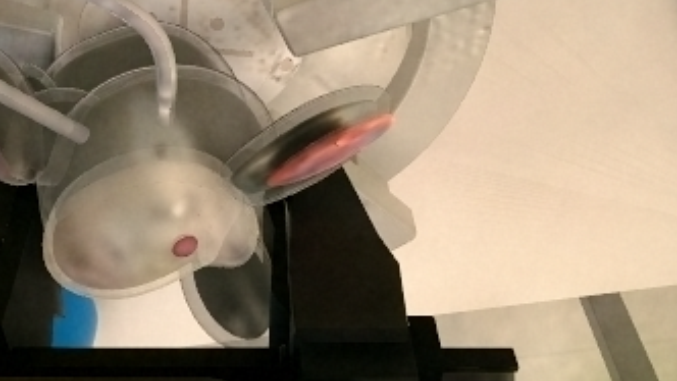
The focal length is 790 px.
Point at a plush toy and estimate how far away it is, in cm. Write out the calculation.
Position in the image: (119, 168)
Endpoints: (61, 284), (161, 22)
Span in the image = sqrt((161 - 61)^2 + (284 - 22)^2) = 280 px
Actual span: about 4.0 cm
Distance from the camera = focal length * actual span / span in the image = 790 * 4.0 / 280 = 11.3 cm
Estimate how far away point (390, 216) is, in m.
0.18
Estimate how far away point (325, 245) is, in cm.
10.8
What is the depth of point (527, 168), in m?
0.20
